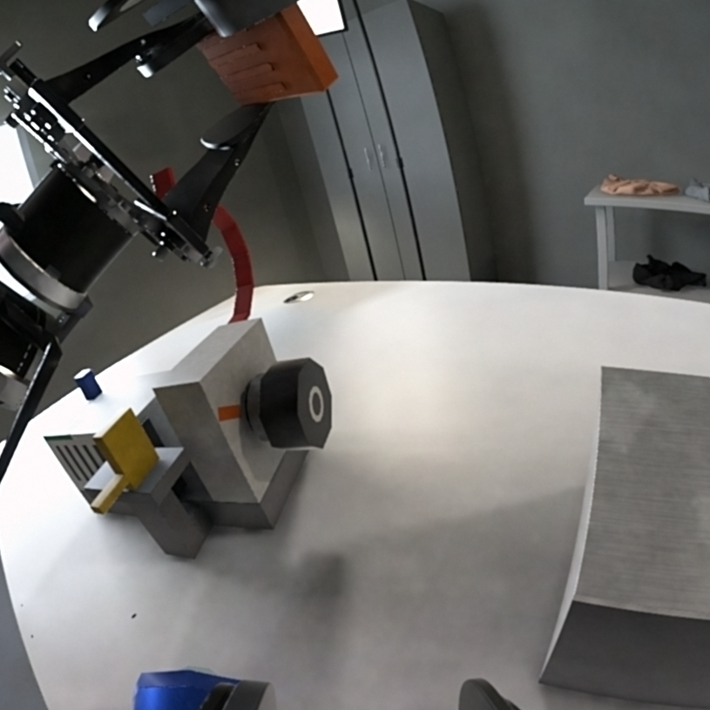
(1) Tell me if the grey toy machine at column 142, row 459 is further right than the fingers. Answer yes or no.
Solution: No.
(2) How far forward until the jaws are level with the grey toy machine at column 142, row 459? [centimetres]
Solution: 14.3
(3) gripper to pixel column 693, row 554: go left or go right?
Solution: right
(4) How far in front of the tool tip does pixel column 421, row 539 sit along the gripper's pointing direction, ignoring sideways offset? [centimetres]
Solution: 16.6
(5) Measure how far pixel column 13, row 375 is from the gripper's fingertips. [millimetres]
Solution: 190
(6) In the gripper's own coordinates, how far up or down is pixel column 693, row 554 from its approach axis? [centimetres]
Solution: up 1.8
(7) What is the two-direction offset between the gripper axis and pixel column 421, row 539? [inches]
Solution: right 1.9 and down 2.0
